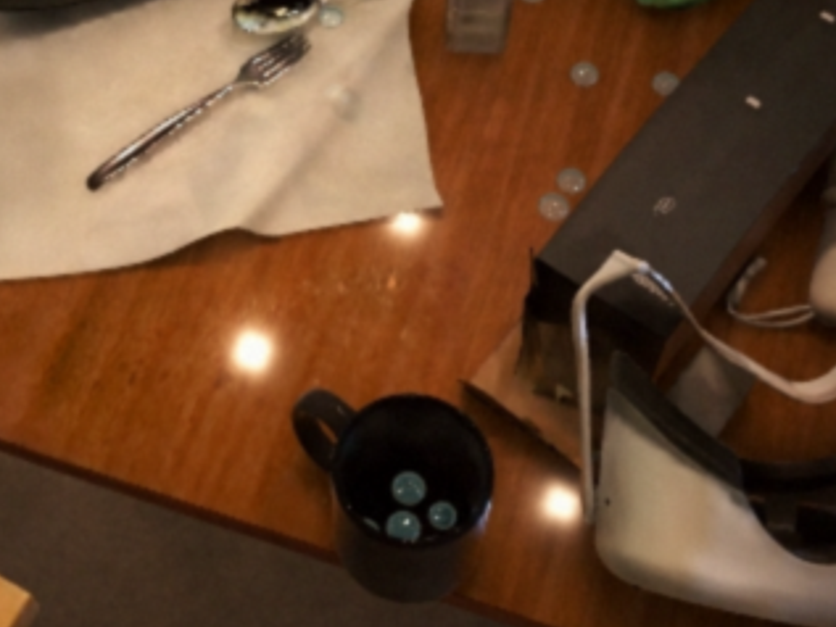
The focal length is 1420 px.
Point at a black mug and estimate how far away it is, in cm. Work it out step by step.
Position in the image: (391, 430)
Endpoints: (332, 509), (490, 453)
Apparent span = sqrt((490 - 332)^2 + (509 - 453)^2) = 168 px
True span ≈ 8.5 cm
Depth = focal length * true span / apparent span = 1420 * 8.5 / 168 = 71.8 cm
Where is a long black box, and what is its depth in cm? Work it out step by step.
Position in the image: (745, 101)
Endpoints: (677, 84), (803, 186)
Apparent span = sqrt((803 - 677)^2 + (186 - 84)^2) = 162 px
True span ≈ 10.3 cm
Depth = focal length * true span / apparent span = 1420 * 10.3 / 162 = 90.3 cm
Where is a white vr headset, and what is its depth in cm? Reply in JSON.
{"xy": [713, 536], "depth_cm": 68.5}
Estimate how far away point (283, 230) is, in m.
0.90
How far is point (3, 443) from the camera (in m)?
0.84
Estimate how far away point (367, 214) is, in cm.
90.1
